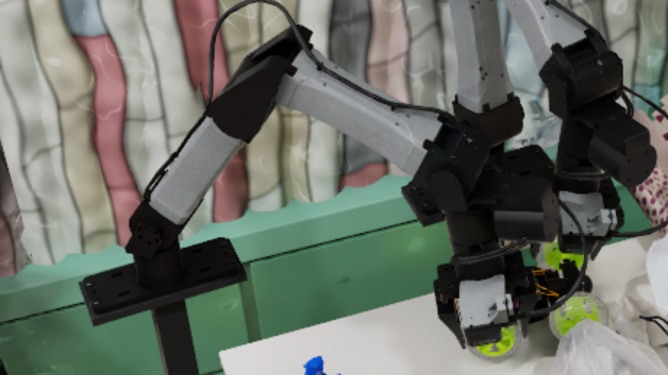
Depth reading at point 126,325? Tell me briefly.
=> 9.5 ft.
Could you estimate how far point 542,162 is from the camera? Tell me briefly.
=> That's 7.4 ft.
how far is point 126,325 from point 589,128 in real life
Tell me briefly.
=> My estimate is 4.0 ft.
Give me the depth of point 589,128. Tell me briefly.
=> Roughly 6.3 ft from the viewpoint.
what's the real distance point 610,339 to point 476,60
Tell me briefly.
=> I get 1.4 ft.
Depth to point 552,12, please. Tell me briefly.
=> The depth is 6.2 ft.
